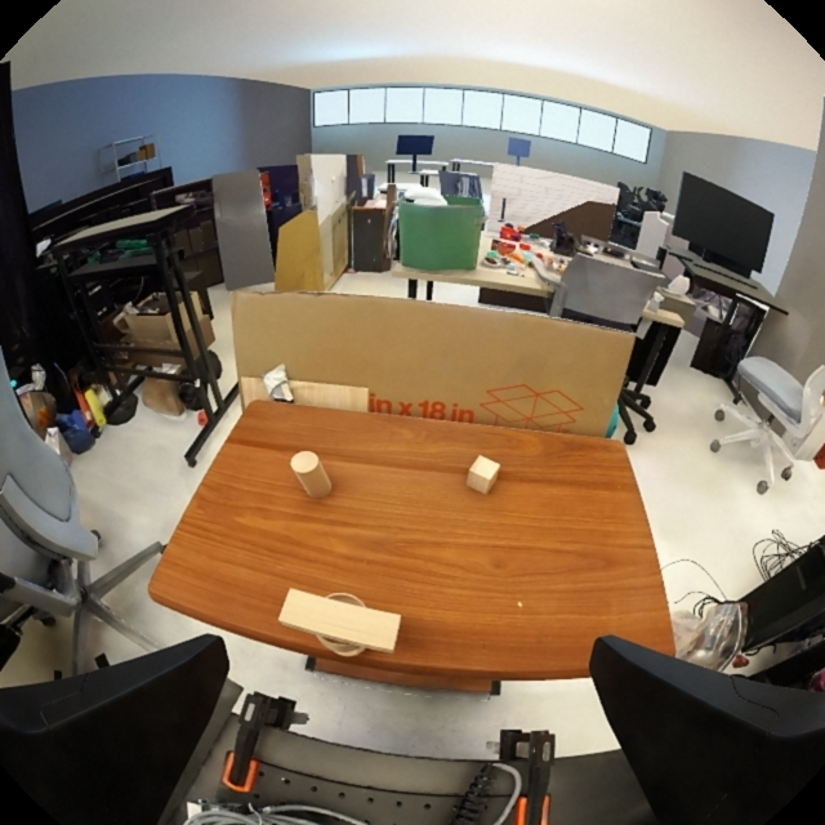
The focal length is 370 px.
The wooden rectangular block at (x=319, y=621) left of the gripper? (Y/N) Y
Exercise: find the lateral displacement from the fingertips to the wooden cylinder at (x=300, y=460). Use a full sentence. The TCP must translate sideways to align with the wooden cylinder at (x=300, y=460), by 12.2 cm left.
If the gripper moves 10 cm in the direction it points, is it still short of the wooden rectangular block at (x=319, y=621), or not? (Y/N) Y
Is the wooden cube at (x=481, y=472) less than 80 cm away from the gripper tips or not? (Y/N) Y
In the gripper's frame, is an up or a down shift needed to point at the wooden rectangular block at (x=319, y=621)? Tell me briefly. Shift down.
